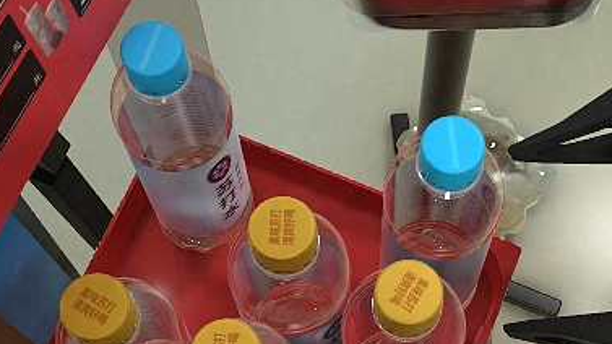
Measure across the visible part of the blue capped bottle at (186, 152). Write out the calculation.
True size ≈ 5.6 cm
Edge pixels: (134, 167), (238, 138)
Size in the image = sqrt((238 - 134)^2 + (167 - 138)^2) = 108 px
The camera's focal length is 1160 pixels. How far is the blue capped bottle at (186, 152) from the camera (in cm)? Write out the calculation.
Depth = focal length * true size / size in the image = 1160 * 5.6 / 108 = 60.1 cm
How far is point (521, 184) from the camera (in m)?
1.437
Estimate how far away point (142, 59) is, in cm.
52.6
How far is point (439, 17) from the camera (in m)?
0.753
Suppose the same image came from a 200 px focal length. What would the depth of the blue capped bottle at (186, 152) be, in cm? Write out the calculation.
Depth = focal length * true size / size in the image = 200 * 5.6 / 108 = 10.4 cm
